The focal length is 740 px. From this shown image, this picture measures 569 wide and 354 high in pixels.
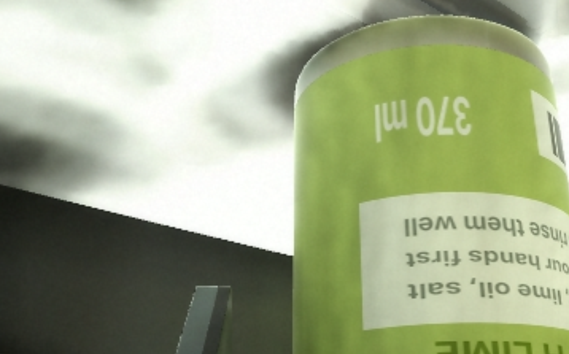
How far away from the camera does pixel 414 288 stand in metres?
0.142

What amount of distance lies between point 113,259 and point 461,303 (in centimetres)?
17.5

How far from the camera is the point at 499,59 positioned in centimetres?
16.3

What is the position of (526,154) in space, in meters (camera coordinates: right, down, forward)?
(0.052, -0.005, 0.156)

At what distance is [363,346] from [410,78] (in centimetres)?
5.8

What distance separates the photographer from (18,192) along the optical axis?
0.269 m

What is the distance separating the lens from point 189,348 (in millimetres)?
128

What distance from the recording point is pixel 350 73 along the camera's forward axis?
0.550ft

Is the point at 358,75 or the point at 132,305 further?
the point at 132,305

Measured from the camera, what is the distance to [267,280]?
329 millimetres

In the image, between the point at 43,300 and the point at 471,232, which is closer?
the point at 471,232

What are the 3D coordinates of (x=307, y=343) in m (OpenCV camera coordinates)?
(0.005, 0.035, 0.156)

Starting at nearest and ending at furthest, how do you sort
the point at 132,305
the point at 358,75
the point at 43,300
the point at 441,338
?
the point at 441,338 → the point at 358,75 → the point at 43,300 → the point at 132,305

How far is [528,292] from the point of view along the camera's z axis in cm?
14.2

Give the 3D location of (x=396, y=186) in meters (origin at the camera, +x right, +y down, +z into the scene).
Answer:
(0.023, 0.002, 0.151)

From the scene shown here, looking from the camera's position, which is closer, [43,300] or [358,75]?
[358,75]

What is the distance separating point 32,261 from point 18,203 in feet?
0.069

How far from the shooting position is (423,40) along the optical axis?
163 millimetres

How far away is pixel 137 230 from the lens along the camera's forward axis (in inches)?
11.59

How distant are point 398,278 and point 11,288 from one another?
0.161 metres

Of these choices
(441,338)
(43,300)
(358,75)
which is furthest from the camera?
(43,300)

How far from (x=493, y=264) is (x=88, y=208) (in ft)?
0.597

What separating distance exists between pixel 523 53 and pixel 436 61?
0.024 meters
